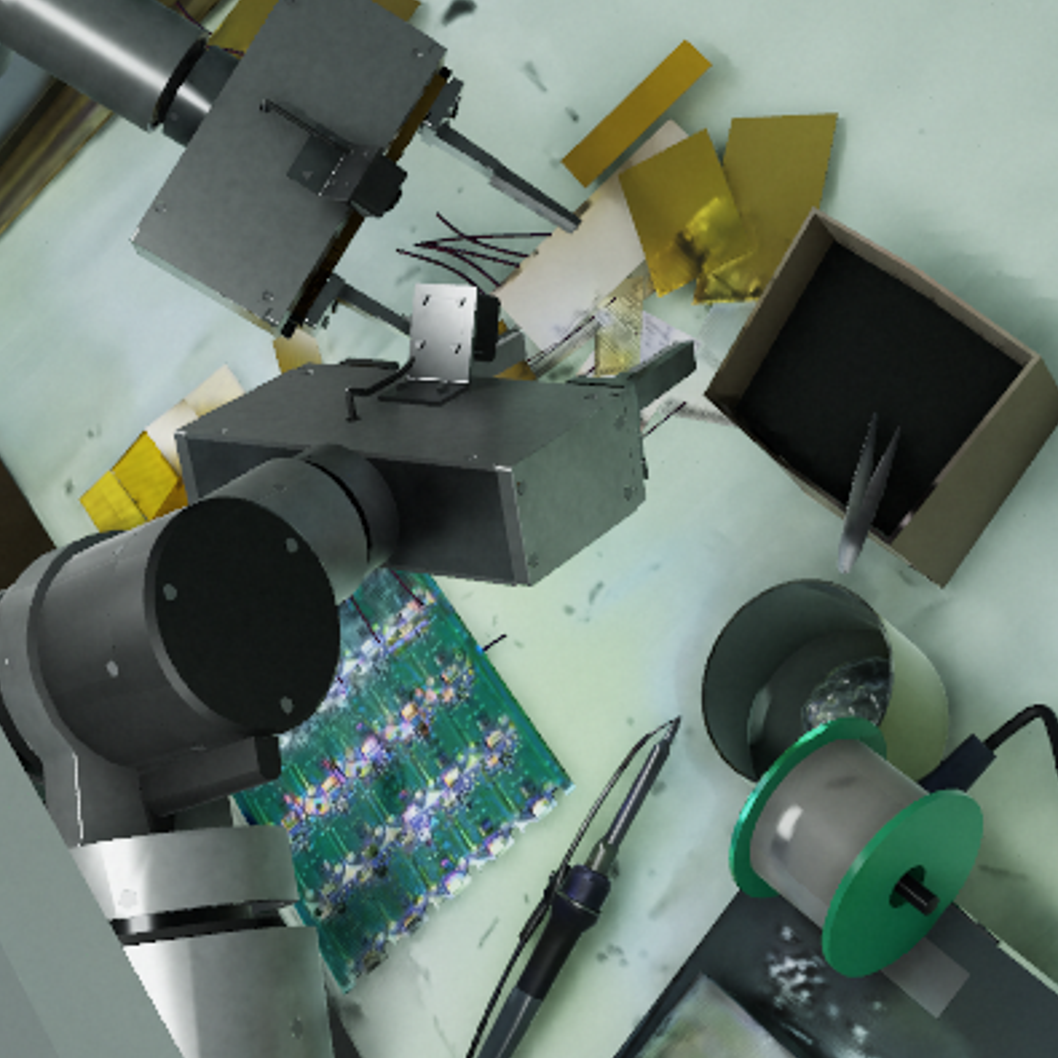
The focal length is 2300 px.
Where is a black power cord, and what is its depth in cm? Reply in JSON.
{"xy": [970, 751], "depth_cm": 88.8}
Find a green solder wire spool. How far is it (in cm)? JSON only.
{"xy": [788, 828], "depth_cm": 80.5}
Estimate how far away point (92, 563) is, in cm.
61.3
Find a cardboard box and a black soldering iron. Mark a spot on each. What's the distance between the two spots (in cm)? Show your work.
Cardboard box: pixel (960, 381), depth: about 96.7 cm
Black soldering iron: pixel (577, 912), depth: about 97.0 cm
Offset across the image: about 27.6 cm
Depth offset = 97.0 - 96.7 = 0.3 cm
Distance = sqrt(offset across the image^2 + depth offset^2) = sqrt(27.6^2 + 0.3^2) = 27.6 cm
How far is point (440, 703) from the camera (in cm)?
106.3
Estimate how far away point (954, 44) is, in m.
1.07
